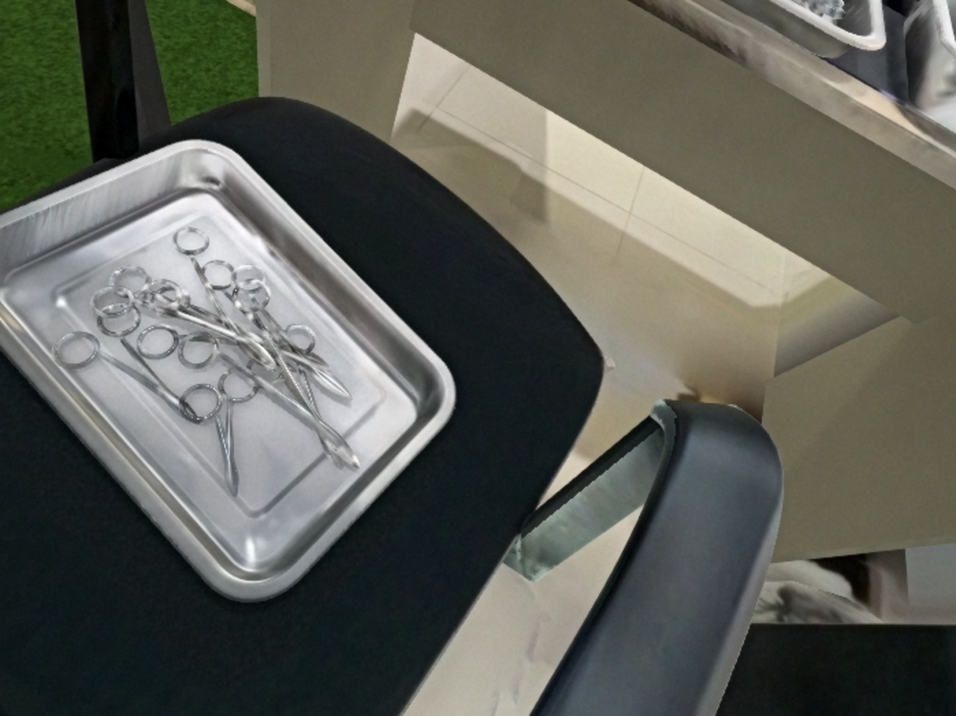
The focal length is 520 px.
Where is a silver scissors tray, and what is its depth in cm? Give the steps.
Position in the image: (64, 237)
Endpoints: (53, 194), (363, 512)
Apparent size = √((363 − 53)² + (512 − 194)²) = 444 px
Real size ≈ 31.9 cm
Distance from the camera = focal length × real size / apparent size = 520 × 31.9 / 444 = 37.4 cm
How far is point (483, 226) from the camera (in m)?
0.562
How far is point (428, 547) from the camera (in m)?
0.384
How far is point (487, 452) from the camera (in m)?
0.432
